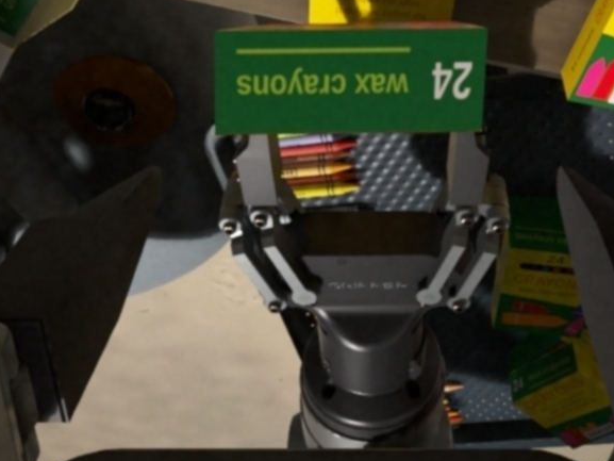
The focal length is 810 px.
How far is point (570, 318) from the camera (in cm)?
60.8
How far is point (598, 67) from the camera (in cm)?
41.1
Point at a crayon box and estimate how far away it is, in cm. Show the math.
Location: (398, 83)
Opposite edges: (215, 79), (485, 76)
Size in pixels = √((485 − 215)² + (79 − 76)²) = 270 px
Actual size ≈ 6.8 cm
Depth = focal length × actual size ÷ size in pixels = 810 × 6.8 ÷ 270 = 20.4 cm
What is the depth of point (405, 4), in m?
0.38
